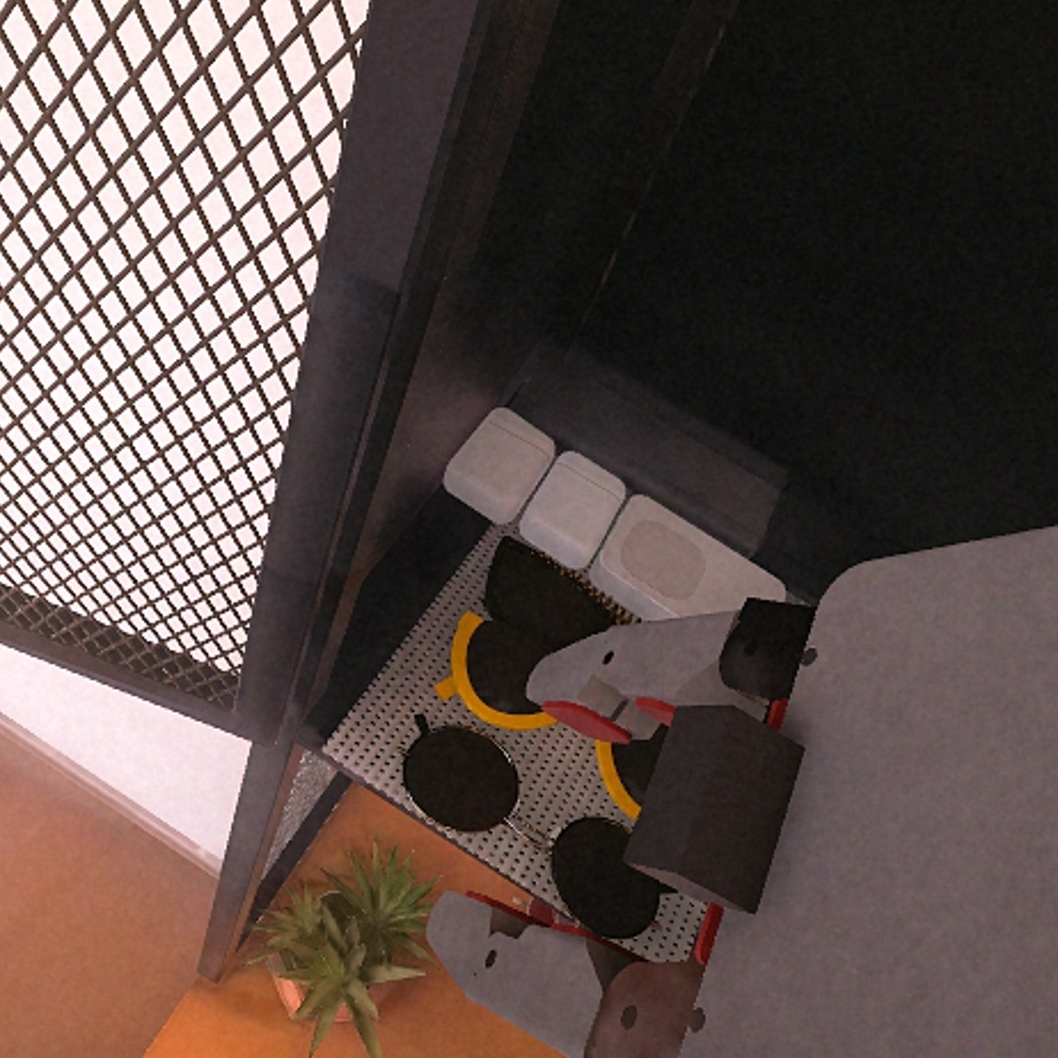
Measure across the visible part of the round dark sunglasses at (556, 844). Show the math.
True size ≈ 12.1 cm
Edge pixels: (412, 744), (656, 913)
Size in the image = √((656 - 412)² + (913 - 744)²) = 297 px
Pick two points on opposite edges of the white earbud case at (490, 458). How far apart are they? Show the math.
True size ≈ 4.4 cm
Edge pixels: (465, 442), (533, 487)
Size in the image = √((533 - 465)² + (487 - 442)²) = 82 px
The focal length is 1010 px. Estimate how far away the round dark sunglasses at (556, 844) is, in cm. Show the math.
Depth = focal length · true size / size in the image = 1010 · 12.1 / 297 = 41.1 cm
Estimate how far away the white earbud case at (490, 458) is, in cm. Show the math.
Depth = focal length · true size / size in the image = 1010 · 4.4 / 82 = 54.2 cm
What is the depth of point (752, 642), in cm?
28.4
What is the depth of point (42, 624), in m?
0.400
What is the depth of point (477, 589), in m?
0.501
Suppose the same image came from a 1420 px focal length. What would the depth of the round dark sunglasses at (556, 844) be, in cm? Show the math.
Depth = focal length · true size / size in the image = 1420 · 12.1 / 297 = 57.9 cm
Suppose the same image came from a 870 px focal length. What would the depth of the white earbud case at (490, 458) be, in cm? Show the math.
Depth = focal length · true size / size in the image = 870 · 4.4 / 82 = 46.7 cm
